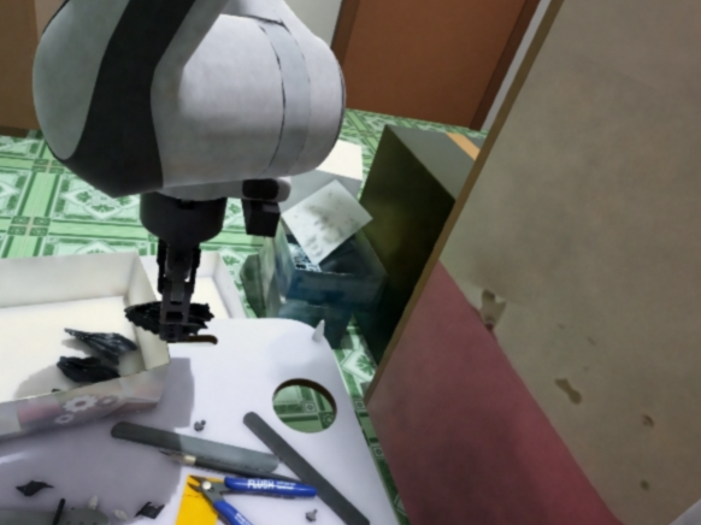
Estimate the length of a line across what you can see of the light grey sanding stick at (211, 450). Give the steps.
Real size ≈ 17.8 cm
Edge pixels: (112, 428), (277, 465)
Size in pixels = sqrt((277 - 112)^2 + (465 - 428)^2) = 169 px
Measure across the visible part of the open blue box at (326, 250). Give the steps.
Real size ≈ 20.6 cm
Edge pixels: (278, 259), (369, 243)
Size in pixels = sqrt((369 - 278)^2 + (259 - 243)^2) = 92 px
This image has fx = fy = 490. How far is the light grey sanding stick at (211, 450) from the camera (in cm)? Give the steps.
Distance = focal length * real size / size in pixels = 490 * 17.8 / 169 = 51.6 cm
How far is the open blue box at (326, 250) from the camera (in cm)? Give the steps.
Distance = focal length * real size / size in pixels = 490 * 20.6 / 92 = 109.7 cm
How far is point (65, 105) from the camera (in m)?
0.224
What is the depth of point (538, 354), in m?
0.550
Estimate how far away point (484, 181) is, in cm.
64.8
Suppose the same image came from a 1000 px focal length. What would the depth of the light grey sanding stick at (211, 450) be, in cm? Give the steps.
Distance = focal length * real size / size in pixels = 1000 * 17.8 / 169 = 105.3 cm
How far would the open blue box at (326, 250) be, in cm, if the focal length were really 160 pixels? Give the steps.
Distance = focal length * real size / size in pixels = 160 * 20.6 / 92 = 35.8 cm
